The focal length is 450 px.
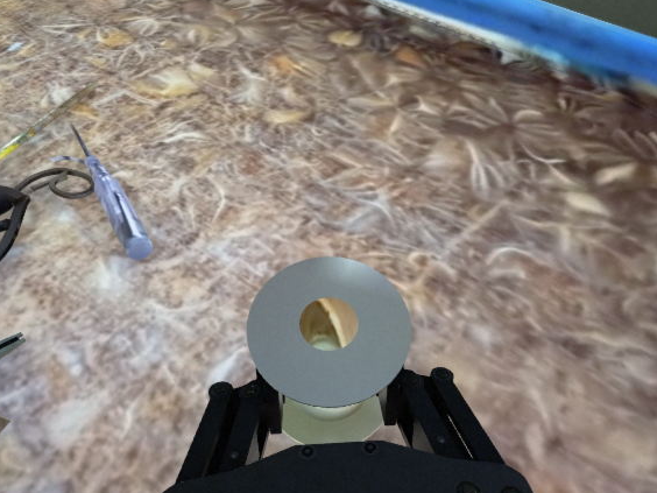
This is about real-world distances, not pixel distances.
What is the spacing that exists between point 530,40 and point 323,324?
34.4 centimetres

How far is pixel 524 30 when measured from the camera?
38.0 centimetres

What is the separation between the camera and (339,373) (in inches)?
5.30

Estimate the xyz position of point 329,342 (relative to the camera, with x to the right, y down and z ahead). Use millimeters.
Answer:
(0, 37, 177)

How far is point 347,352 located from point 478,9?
1.204ft

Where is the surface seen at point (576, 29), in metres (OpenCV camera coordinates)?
(0.197, -0.172, 0.359)

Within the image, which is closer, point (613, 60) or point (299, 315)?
point (299, 315)

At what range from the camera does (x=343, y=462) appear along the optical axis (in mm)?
116

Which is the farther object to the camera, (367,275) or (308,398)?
(367,275)

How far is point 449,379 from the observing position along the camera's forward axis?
0.478ft

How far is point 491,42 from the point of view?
1.318 feet

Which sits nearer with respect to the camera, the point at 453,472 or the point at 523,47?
the point at 453,472

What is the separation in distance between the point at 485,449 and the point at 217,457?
79 mm

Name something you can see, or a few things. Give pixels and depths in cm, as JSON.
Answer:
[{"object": "pale grey spool", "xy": [325, 338], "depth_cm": 17.4}, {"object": "translucent screwdriver", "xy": [115, 213], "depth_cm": 24.0}]

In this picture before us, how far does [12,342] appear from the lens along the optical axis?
193 mm

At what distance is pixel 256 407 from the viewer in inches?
5.43

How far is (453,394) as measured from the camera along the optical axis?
140mm

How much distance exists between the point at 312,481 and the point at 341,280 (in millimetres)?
64
